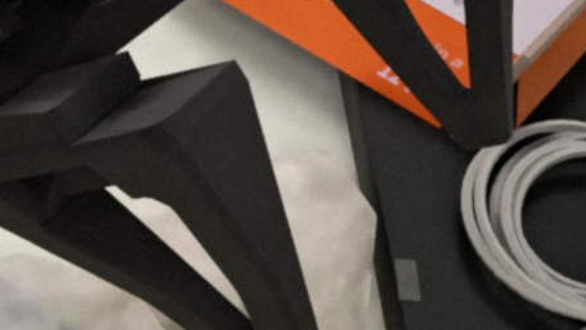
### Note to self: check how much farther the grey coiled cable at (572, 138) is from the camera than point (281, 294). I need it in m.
about 0.26 meters

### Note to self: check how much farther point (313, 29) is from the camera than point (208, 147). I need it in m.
about 0.31 meters

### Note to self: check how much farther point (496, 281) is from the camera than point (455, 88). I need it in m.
about 0.13 meters

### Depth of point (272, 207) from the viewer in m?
about 0.20 meters

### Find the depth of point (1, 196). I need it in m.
about 0.21 meters

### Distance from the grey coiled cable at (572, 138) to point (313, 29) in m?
about 0.12 meters

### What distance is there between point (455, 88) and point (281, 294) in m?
about 0.10 meters

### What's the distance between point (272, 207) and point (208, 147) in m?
about 0.02 meters

